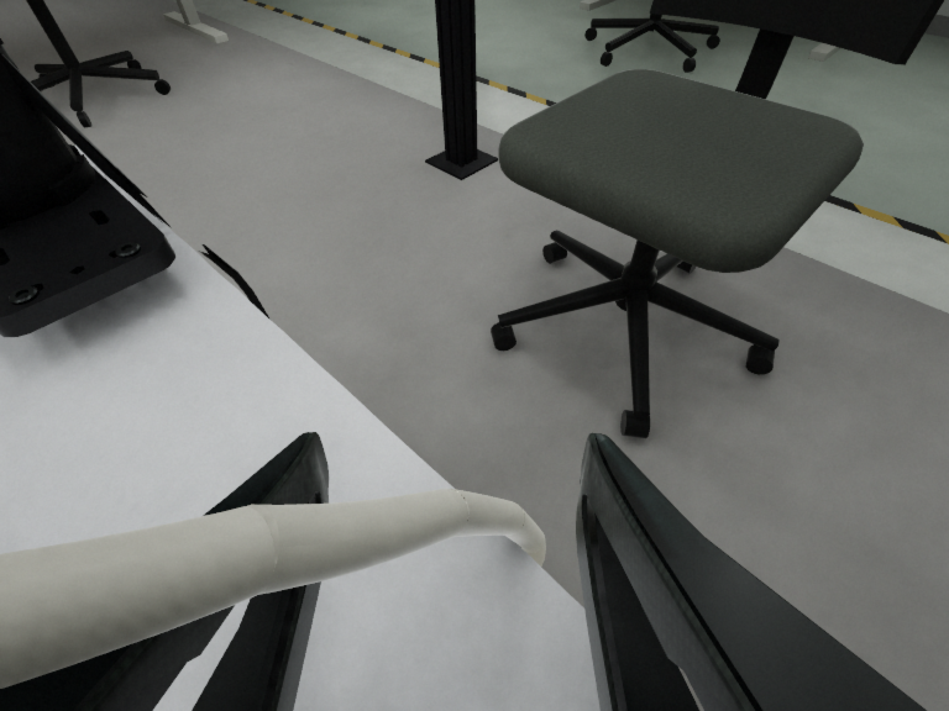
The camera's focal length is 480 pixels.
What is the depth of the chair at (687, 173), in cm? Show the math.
Real span ≈ 45.1 cm
Edge pixels: (546, 107), (801, 226)
Apparent span = √((801 - 546)² + (226 - 107)²) = 281 px
Depth = focal length · real span / apparent span = 480 · 45.1 / 281 = 77.0 cm
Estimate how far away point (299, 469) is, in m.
0.088
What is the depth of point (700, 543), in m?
0.067
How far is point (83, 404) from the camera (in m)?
0.187
